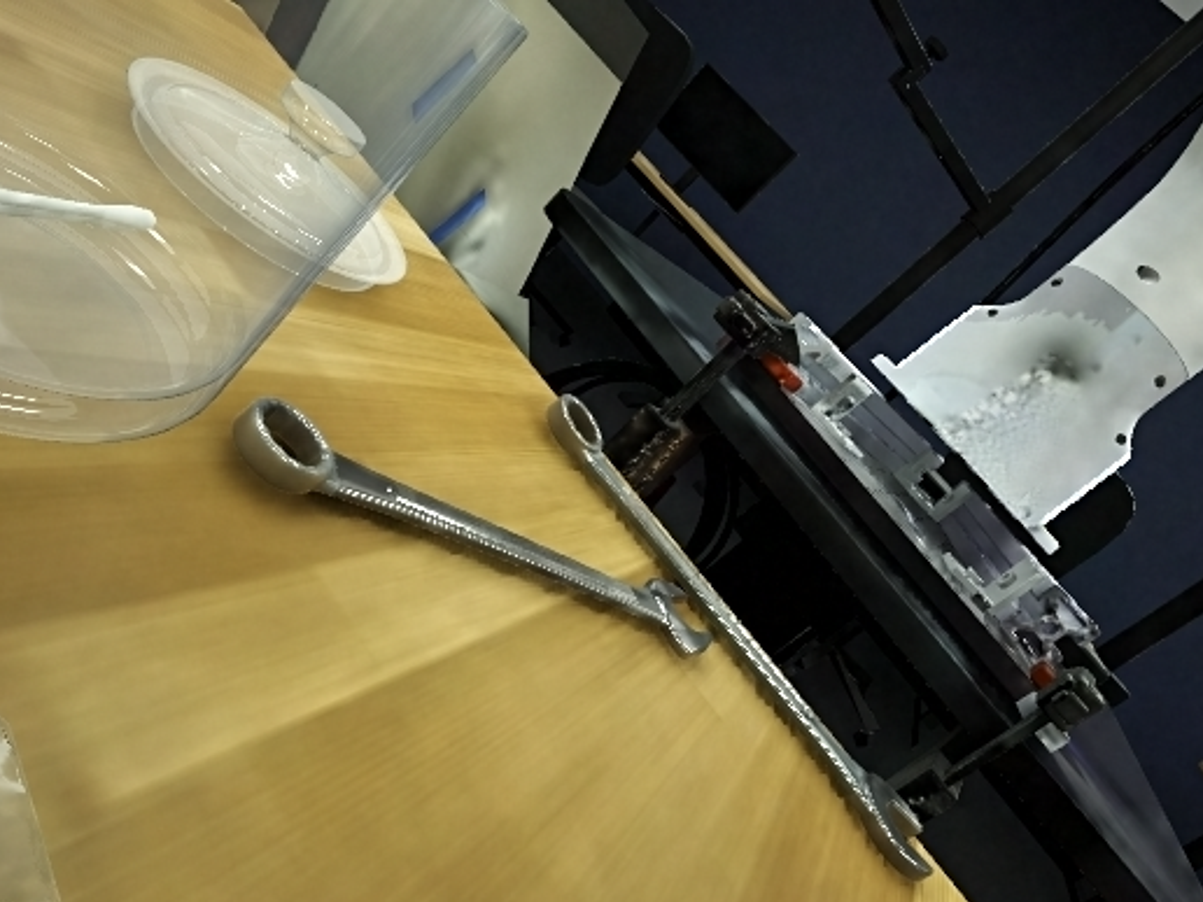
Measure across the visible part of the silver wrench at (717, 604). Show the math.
Real size ≈ 20.0 cm
Opposite edges: (557, 401), (931, 876)
Size in the image = √((931 − 557)² + (876 − 401)²) = 605 px
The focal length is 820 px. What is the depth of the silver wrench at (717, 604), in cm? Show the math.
Depth = focal length × real size / size in the image = 820 × 20.0 / 605 = 27.1 cm
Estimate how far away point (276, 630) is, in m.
0.139
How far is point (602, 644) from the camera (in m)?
0.222
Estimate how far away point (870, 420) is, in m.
0.662
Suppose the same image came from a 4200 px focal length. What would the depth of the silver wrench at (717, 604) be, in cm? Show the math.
Depth = focal length × real size / size in the image = 4200 × 20.0 / 605 = 138.8 cm
